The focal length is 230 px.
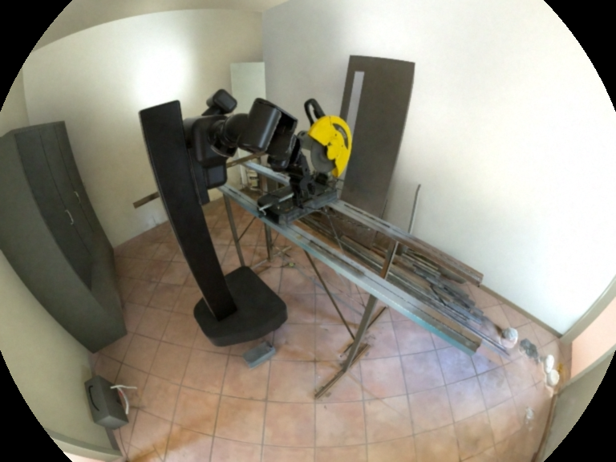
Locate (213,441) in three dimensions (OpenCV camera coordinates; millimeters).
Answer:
(-574, 1281, 874)

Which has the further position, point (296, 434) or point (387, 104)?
point (387, 104)

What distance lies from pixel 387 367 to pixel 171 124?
1830 millimetres

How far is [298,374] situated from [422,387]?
86.2 centimetres

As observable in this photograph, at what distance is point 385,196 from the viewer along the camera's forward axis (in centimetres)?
200.7

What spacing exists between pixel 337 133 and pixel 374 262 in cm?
144.7

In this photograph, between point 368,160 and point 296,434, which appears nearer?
point 296,434

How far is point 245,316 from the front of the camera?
4.590ft

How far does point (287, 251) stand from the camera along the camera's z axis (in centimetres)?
230.8

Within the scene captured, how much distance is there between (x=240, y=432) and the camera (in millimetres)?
951

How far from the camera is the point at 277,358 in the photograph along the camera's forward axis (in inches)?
55.07

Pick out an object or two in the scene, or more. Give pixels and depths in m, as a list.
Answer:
- grey rectangular block (261, 351): 1.365 m

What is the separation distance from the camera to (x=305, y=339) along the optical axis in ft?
5.01

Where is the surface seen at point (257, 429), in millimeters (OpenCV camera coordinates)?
(-308, 1200, 982)

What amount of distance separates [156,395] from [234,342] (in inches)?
29.95

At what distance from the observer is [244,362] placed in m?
1.36

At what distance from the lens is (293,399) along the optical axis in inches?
45.86

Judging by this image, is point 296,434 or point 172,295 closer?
point 296,434
